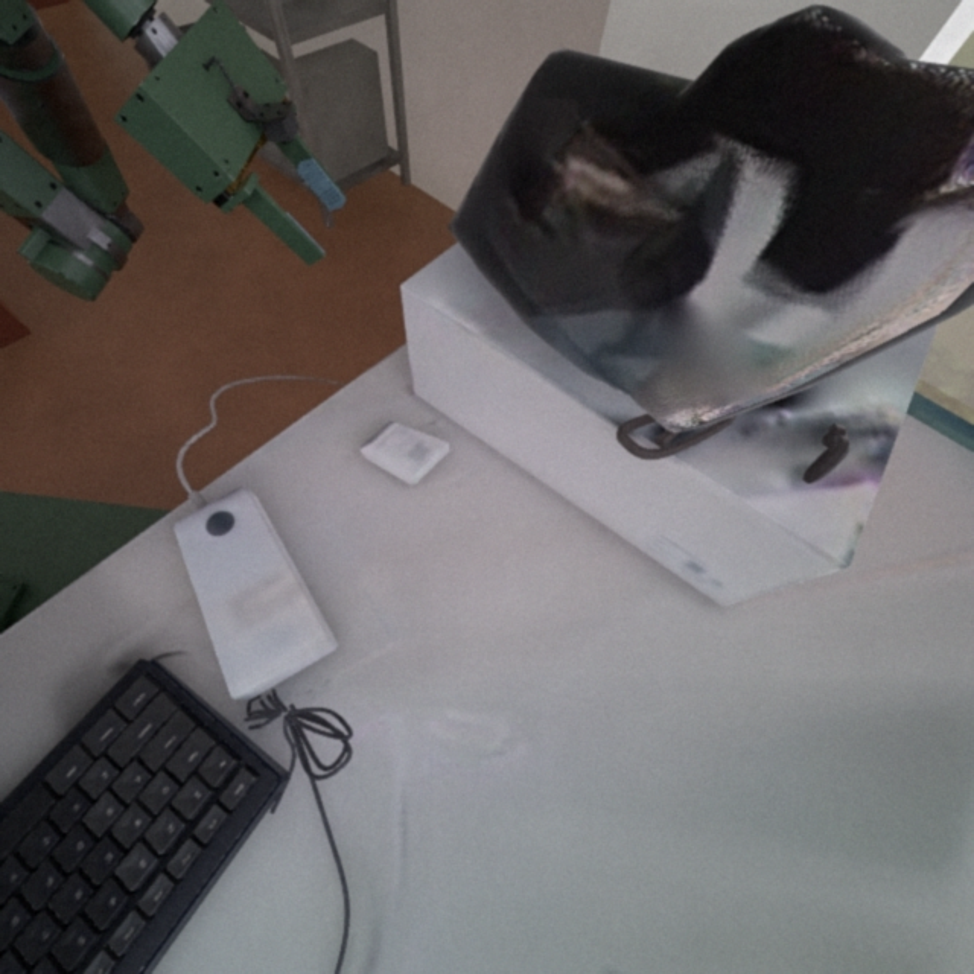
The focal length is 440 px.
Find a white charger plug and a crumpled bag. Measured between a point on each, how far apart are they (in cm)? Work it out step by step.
White charger plug: pixel (402, 452), depth ≈ 38.5 cm
Crumpled bag: pixel (825, 268), depth ≈ 15.4 cm
Gap in the image plane ≈ 19.9 cm
Depth gap = 38.5 - 15.4 = 23.1 cm
Straight-line distance = sqrt(gap in the image plane^2 + depth gap^2) = sqrt(19.9^2 + 23.1^2) = 30.5 cm
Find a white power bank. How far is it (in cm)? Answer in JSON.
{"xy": [244, 607], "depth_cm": 31.5}
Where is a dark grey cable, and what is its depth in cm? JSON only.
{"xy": [349, 752], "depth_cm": 25.8}
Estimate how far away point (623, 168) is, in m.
0.20
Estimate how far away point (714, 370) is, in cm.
20.5
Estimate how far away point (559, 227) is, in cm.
22.9
